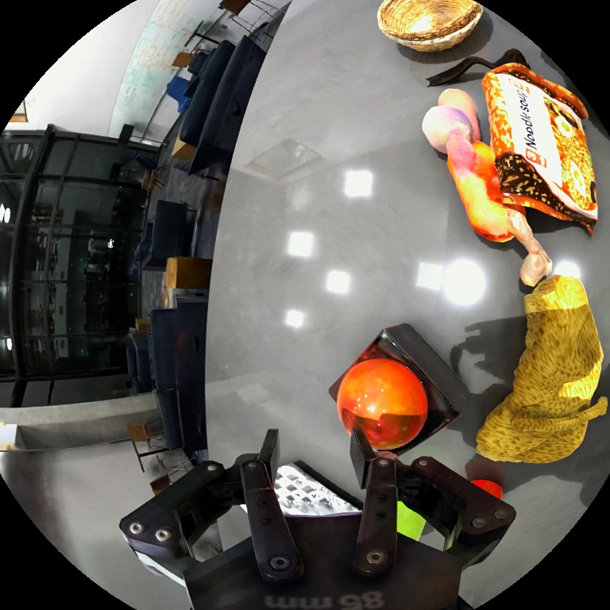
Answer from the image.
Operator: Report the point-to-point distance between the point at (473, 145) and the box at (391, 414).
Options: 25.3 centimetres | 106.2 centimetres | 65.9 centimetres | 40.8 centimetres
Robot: 25.3 centimetres
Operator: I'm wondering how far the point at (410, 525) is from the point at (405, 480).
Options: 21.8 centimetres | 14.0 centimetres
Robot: 21.8 centimetres
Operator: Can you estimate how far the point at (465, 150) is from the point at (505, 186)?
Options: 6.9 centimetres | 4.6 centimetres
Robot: 4.6 centimetres
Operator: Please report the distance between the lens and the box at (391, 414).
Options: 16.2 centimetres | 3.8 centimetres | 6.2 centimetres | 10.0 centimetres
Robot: 16.2 centimetres
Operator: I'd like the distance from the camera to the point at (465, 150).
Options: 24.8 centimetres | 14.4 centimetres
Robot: 14.4 centimetres
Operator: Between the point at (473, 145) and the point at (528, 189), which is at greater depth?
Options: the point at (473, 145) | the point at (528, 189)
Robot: the point at (473, 145)
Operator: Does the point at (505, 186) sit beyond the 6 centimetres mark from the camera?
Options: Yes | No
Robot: Yes
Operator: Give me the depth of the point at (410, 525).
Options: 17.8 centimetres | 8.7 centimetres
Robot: 17.8 centimetres
